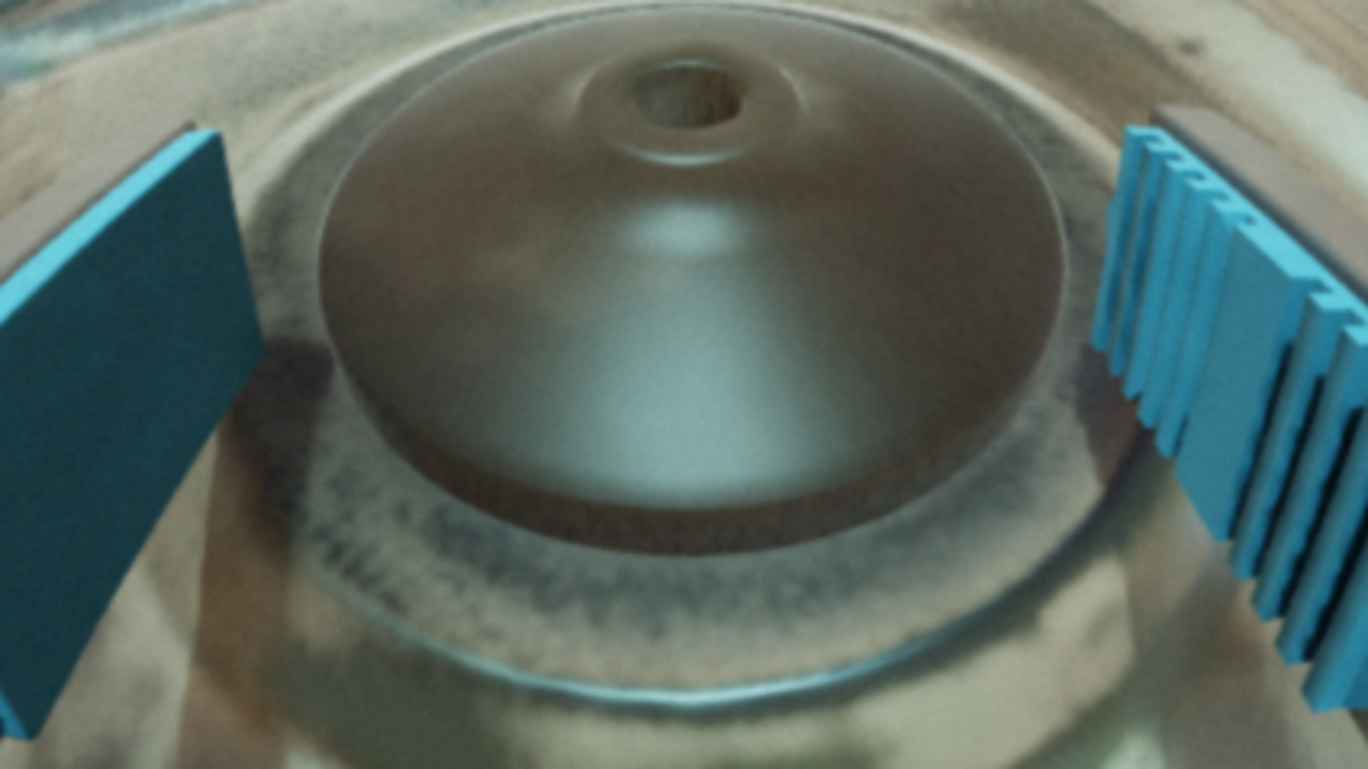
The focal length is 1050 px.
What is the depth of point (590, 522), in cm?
8.3
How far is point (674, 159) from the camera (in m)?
0.093
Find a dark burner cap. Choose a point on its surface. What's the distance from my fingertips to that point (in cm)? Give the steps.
Where the fingertips would meet: pixel (669, 232), depth: about 8.5 cm
Dark burner cap: pixel (629, 249), depth: about 9.2 cm
Forward = object depth - fingertip depth = 9.2 - 8.5 = 0.7 cm
Right of the fingertips: about -0.4 cm
Down from the fingertips: about 0.1 cm
Distance = sqrt(forward^2 + right^2 + down^2) = sqrt(0.7^2 + (-0.4)^2 + 0.1^2) = 0.8 cm
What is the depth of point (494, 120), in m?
0.107
